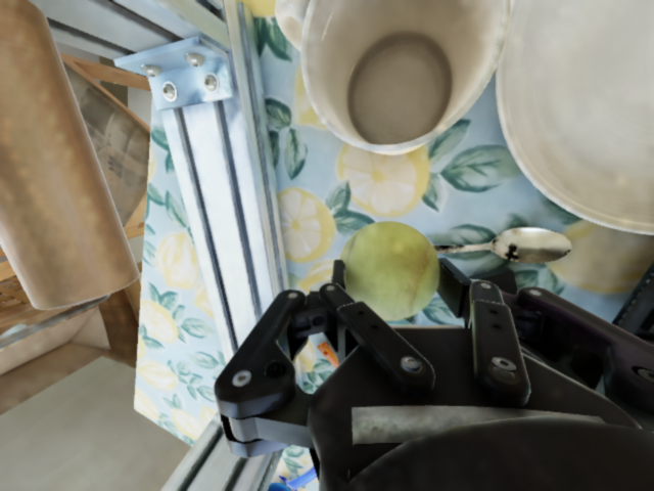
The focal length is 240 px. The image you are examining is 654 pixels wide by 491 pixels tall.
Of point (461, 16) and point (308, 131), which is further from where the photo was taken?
point (308, 131)

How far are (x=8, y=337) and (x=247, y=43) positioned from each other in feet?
0.74

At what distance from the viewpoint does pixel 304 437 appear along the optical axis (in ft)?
0.22

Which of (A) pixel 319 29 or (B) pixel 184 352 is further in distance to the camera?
(B) pixel 184 352

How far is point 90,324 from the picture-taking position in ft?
3.13

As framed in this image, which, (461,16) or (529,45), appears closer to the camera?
(461,16)

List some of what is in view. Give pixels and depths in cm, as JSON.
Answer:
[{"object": "metal spoon", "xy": [545, 240], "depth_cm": 18.3}]

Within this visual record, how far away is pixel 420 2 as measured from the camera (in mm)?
133

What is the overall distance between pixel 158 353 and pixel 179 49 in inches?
16.92

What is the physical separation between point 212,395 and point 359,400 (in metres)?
0.43

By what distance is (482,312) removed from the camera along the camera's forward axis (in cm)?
8.9

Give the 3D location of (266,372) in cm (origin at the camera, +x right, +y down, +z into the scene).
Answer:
(-1.8, 3.8, 7.2)

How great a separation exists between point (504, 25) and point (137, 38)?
0.20 m

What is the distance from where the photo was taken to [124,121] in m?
0.64

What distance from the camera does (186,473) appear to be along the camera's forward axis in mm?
223

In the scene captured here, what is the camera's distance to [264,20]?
0.646 feet

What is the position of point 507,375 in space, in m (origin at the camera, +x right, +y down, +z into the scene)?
(0.047, 0.034, 0.063)

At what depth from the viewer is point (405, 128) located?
0.616 feet
